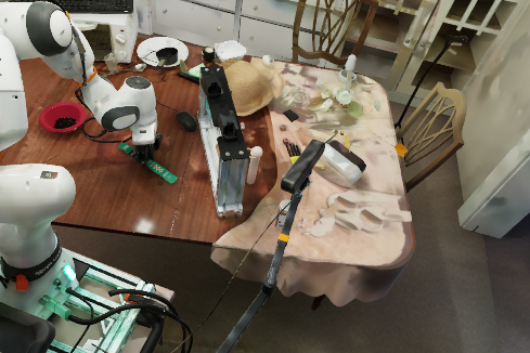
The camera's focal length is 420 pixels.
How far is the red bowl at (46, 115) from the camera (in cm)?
140.6
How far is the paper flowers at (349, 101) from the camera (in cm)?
179.8
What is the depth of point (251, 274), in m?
1.372
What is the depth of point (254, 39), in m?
3.048
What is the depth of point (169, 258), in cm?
206.3
